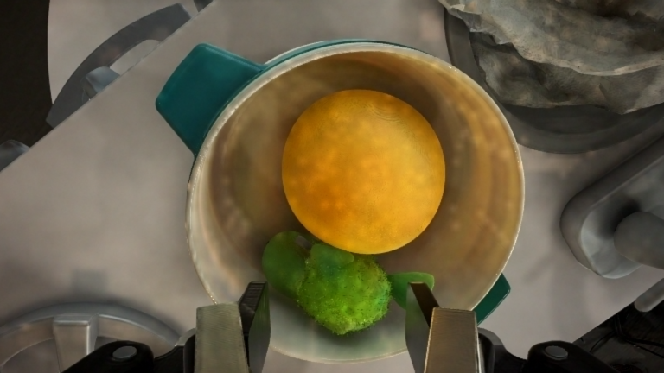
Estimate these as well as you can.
### How much is the distance from the orange yellow ball located at (x=383, y=175) to the green plush toy located at (x=351, y=299), in mm? Spell it out.
fifty-two millimetres

### What's the depth of pixel (x=495, y=3) in this frame, in mm? Spell it out.
two hundred thirteen millimetres

### Kindly provide the distance between pixel (x=495, y=3) and pixel (x=575, y=96). [mm] Spell it out.
ninety-three millimetres

### i need the depth for the green plush toy located at (x=351, y=299)
[mm] Spell it out.
one hundred eighty millimetres

### What distance separates pixel (x=642, y=268) from the camera, in mm? Spell it out.
three hundred six millimetres

### Could you tell me how far apart pixel (x=642, y=268) and pixel (x=437, y=359) really are, in mm? Spell it out.
two hundred eighty-four millimetres

### What's the depth to the orange yellow ball located at (x=383, y=175), in mm? Spell it out.
one hundred fifty-nine millimetres

